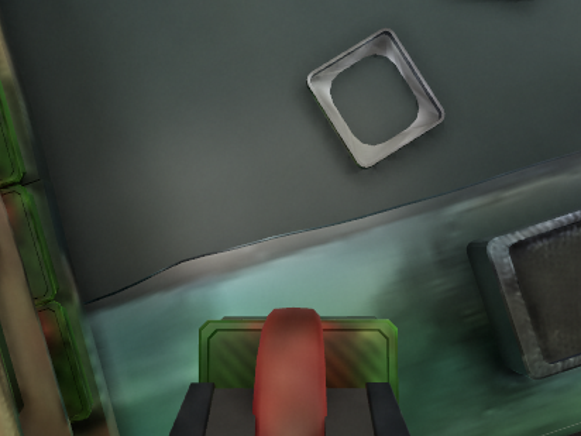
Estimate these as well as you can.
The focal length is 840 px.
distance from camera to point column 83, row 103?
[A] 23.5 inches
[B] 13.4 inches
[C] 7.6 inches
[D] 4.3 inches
[B] 13.4 inches
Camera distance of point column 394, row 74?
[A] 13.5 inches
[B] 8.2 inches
[A] 13.5 inches
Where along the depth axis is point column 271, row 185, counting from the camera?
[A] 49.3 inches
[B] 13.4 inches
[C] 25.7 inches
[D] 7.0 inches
[B] 13.4 inches
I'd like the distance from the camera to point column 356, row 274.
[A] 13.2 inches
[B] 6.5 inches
[A] 13.2 inches
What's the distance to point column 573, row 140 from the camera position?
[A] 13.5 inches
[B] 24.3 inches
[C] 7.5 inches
[A] 13.5 inches
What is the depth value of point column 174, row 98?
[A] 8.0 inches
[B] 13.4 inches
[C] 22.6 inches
[B] 13.4 inches
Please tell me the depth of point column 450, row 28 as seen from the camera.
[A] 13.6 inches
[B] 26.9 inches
[A] 13.6 inches
